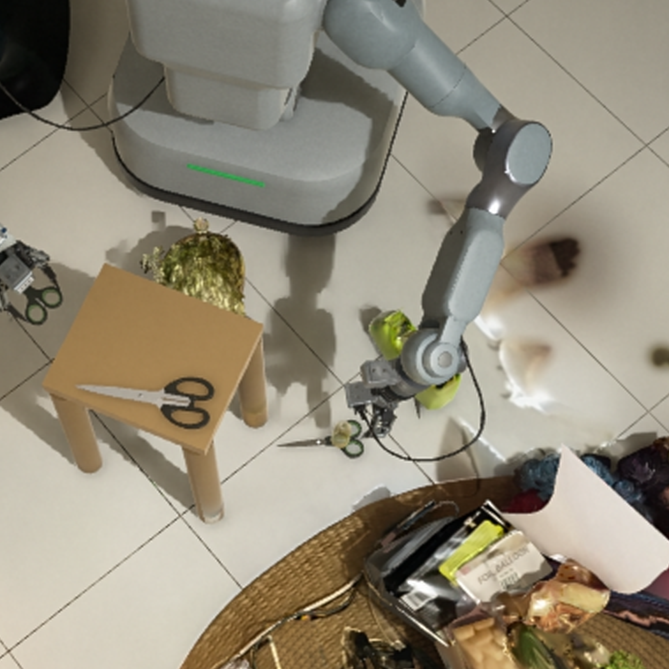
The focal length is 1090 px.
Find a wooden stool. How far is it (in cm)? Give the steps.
Pixel: (172, 330)
Edges: (58, 349), (222, 418)
Apparent size = sqrt((222 - 58)^2 + (418 - 349)^2) = 178 px
Real size ≈ 29.9 cm
Distance = focal length * real size / apparent size = 1090 * 29.9 / 178 = 183.1 cm
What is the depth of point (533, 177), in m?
1.740
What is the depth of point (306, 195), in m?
2.142
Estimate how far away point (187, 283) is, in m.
2.149
